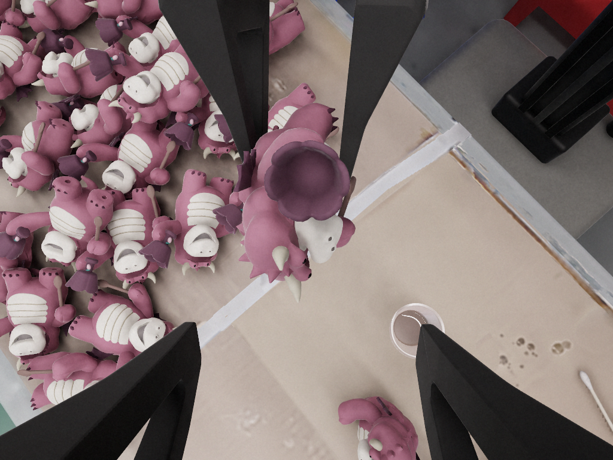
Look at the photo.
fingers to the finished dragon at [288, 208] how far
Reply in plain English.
Looks like 3.6 centimeters.
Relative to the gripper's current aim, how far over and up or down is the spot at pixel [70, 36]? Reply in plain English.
Correction is 21.5 centimeters left and 5.1 centimeters up.
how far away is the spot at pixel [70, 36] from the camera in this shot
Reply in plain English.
I'd say 38.0 centimeters.
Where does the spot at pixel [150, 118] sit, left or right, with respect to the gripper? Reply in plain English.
Left, judging by the image.
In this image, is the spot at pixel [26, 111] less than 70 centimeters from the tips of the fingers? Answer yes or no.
Yes.
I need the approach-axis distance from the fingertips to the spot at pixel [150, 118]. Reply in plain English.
Something like 22.9 centimeters.
